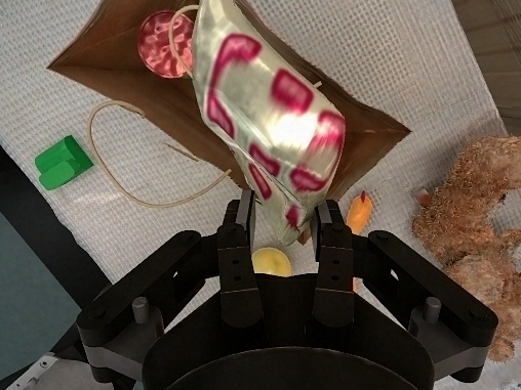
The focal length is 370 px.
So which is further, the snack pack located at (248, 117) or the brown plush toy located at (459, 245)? brown plush toy
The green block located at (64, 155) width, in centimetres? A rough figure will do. 8
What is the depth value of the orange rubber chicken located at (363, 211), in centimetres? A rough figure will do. 60
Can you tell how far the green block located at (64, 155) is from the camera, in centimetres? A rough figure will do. 58
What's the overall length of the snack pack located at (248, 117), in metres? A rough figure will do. 0.11
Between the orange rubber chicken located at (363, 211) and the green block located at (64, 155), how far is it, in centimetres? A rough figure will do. 48
